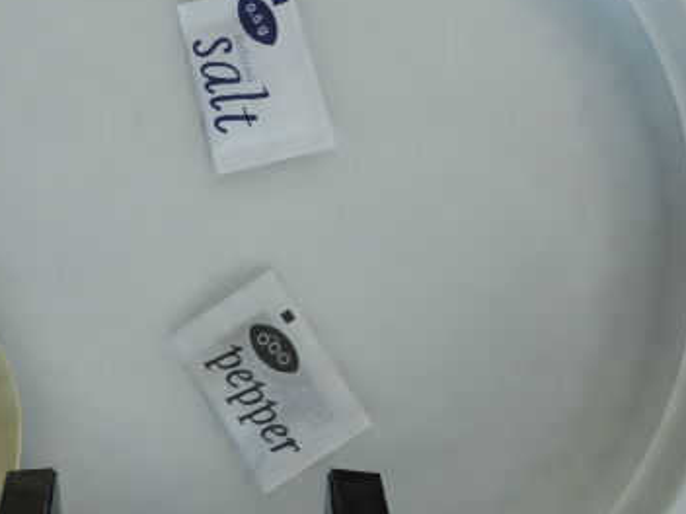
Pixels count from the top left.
In the real world, how wide is the pepper packet at (x=273, y=394)?
26 mm.
Measure longest side of the pepper packet at (x=273, y=394).
38 mm.
